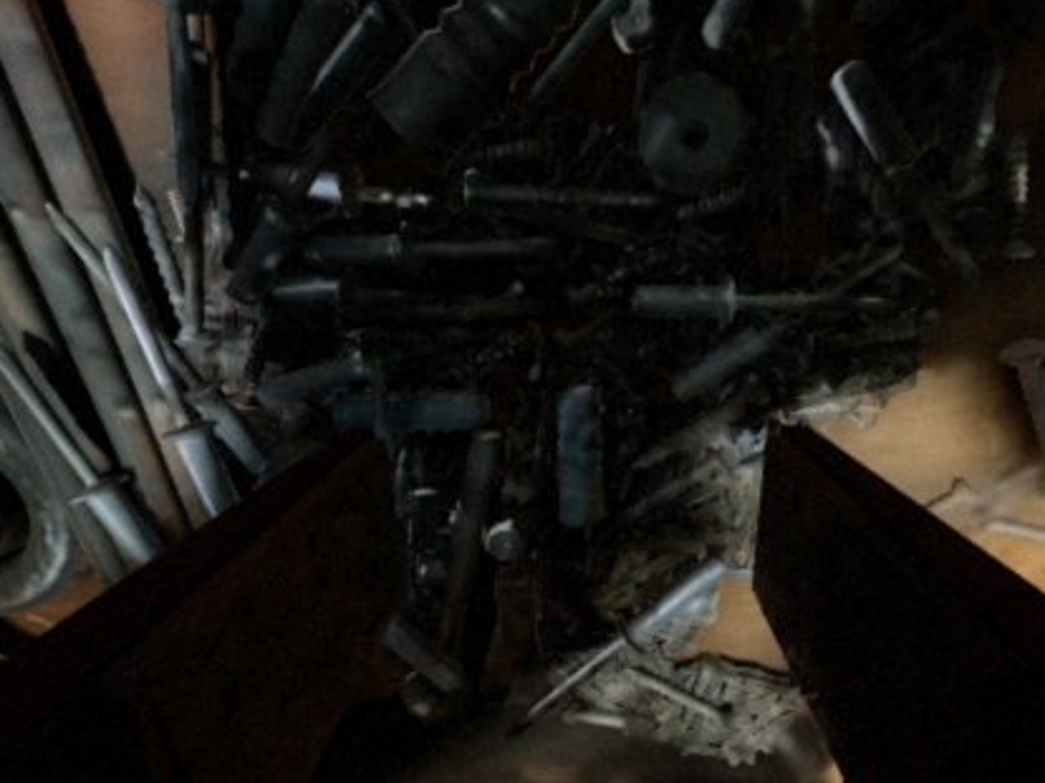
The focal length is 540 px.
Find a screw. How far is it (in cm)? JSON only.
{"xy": [1015, 248], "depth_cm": 9.3}
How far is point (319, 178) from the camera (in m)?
0.085
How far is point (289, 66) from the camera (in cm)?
7.7
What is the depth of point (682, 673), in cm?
12.4
